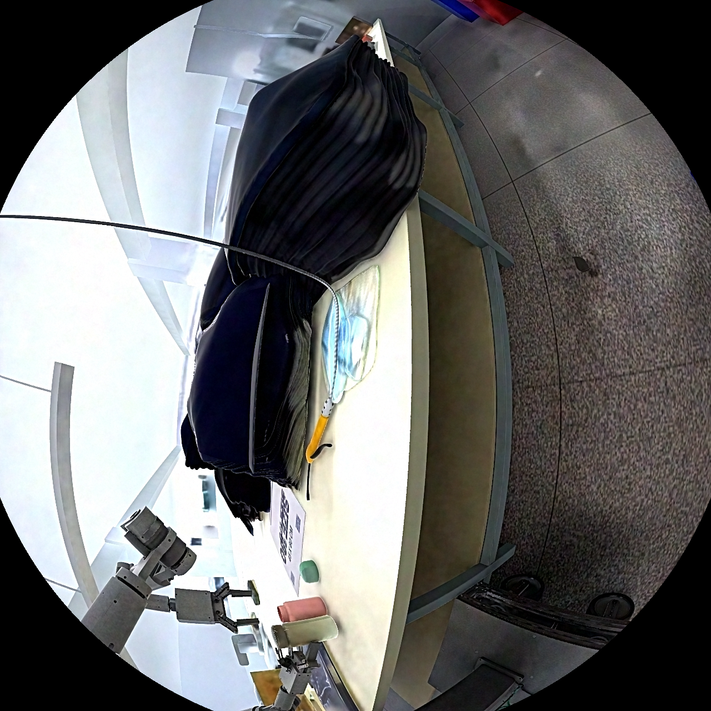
Of the point at x=440, y=619 and the point at x=369, y=185, the more distant from the viewpoint is the point at x=440, y=619.
Looking through the camera, the dark navy clothing @ x=230, y=369 is about 73.4 cm away.
The straight-line distance between the dark navy clothing @ x=230, y=369 and the point at x=481, y=452 is 87.1 cm.
